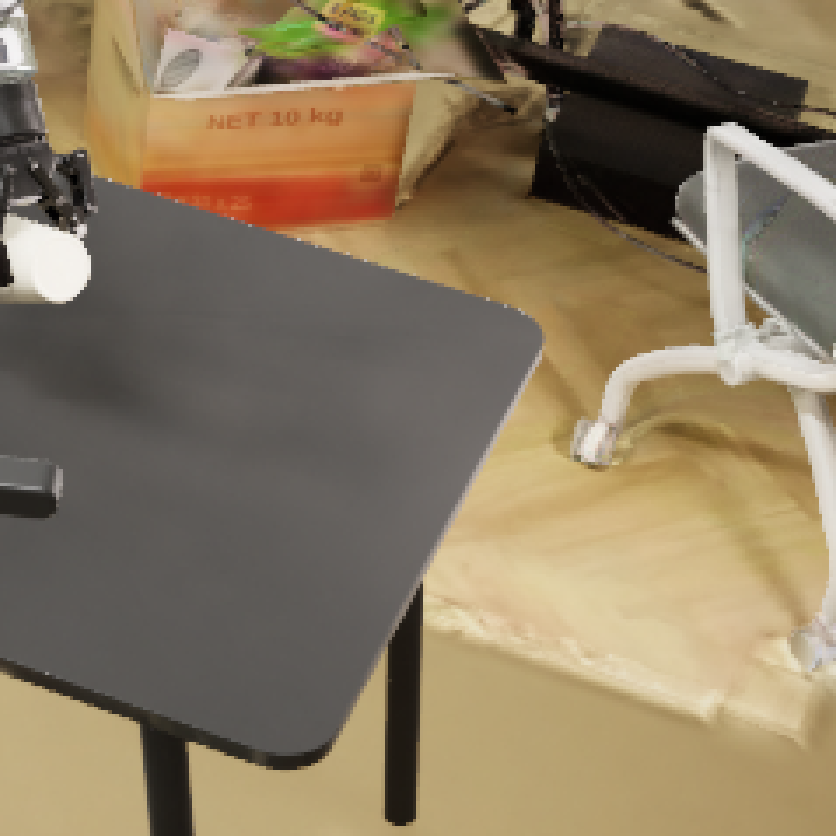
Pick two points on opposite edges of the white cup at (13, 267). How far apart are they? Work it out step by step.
Physical size ≈ 7.6 cm
Endpoints: (13, 217), (13, 303)
Apparent size = 303 - 217 = 86 px
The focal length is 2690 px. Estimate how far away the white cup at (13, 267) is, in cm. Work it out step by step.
Depth = focal length * physical size / apparent size = 2690 * 7.6 / 86 = 237.7 cm
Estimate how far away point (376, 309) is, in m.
2.648
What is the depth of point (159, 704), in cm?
220.6
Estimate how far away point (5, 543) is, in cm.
233.3
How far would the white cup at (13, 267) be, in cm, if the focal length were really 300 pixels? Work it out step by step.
Depth = focal length * physical size / apparent size = 300 * 7.6 / 86 = 26.5 cm
